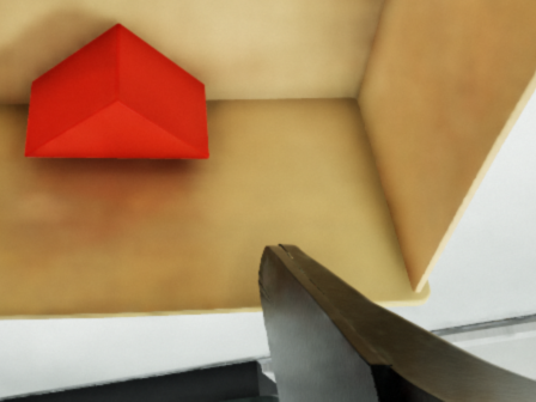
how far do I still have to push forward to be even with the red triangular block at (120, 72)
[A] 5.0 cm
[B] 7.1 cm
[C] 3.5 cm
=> [A]
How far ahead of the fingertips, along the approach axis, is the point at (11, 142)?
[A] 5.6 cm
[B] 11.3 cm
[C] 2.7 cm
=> [A]
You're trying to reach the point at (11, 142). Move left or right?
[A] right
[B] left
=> [B]
